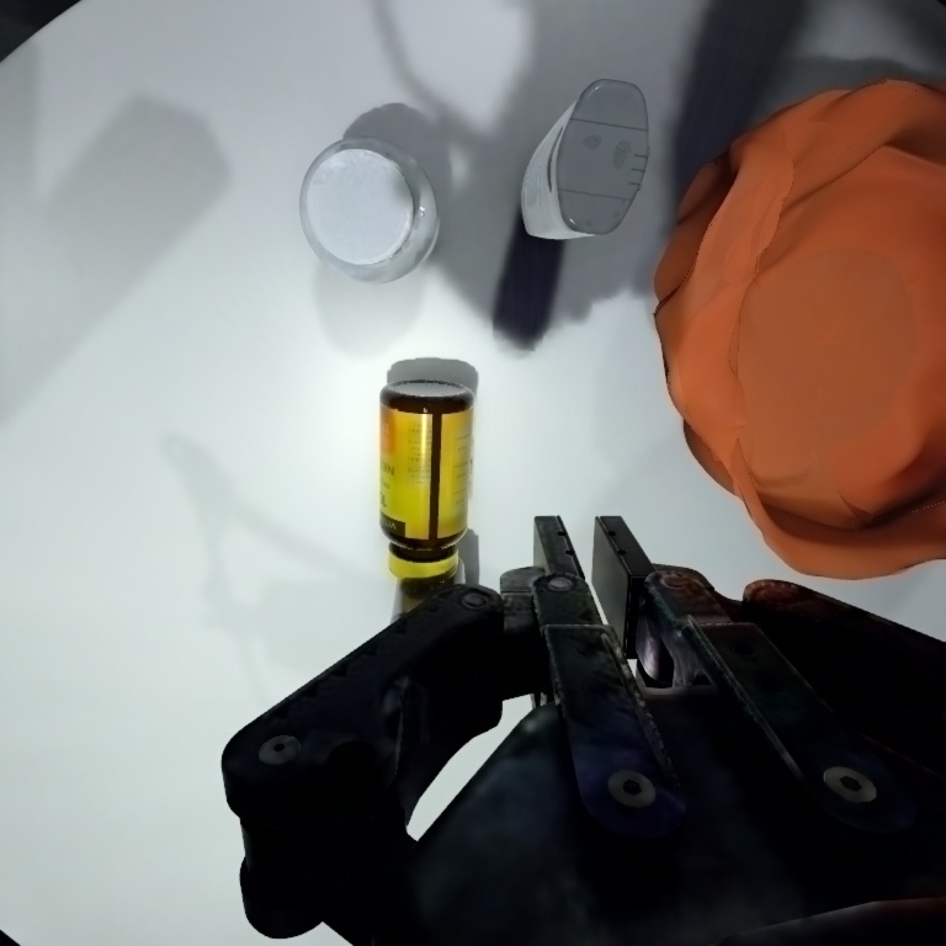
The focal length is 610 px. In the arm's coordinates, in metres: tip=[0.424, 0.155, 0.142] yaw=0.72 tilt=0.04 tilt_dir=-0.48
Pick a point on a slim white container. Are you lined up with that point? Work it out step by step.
Slim white container: at (538, 210)
Spot straight below the gripper: (510, 396)
Gap right in the image ≈ 0.004 m
Gap up in the image ≈ 0.095 m
Image right, in the arm's axes = (cos(yaw), sin(yaw)) = (cos(0.72), sin(0.72)) = (0.752, 0.659)
Image up, in the arm's axes = (-sin(yaw), cos(yaw)) = (-0.659, 0.752)
Move = gap right · image right + gap up · image up = 0.004 · (0.752, 0.659) + 0.095 · (-0.659, 0.752) = (-0.060, 0.074) m
New position = tip + move = (0.424, 0.155) + (-0.060, 0.074) = (0.364, 0.229) m
Distance to move = √((-0.060)² + 0.074²) = 0.095 m
Lined up (within 0.02 m)? 0.095 ≥ 0.02, so no
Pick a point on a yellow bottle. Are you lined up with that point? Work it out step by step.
Yellow bottle: at (408, 436)
Spot straight below the gripper: (510, 396)
Gap right in the image ≈ -0.056 m
Gap up in the image ≈ -0.008 m
Image right, in the arm's axes = (cos(yaw), sin(yaw)) = (cos(0.72), sin(0.72)) = (0.752, 0.659)
Image up, in the arm's axes = (-sin(yaw), cos(yaw)) = (-0.659, 0.752)
Move = gap right · image right + gap up · image up = -0.056 · (0.752, 0.659) + (-0.008) · (-0.659, 0.752) = (-0.037, -0.043) m
New position = tip + move = (0.424, 0.155) + (-0.037, -0.043) = (0.387, 0.112) m
Distance to move = √((-0.037)² + (-0.043)²) = 0.057 m
Lined up (within 0.02 m)? 0.057 ≥ 0.02, so no
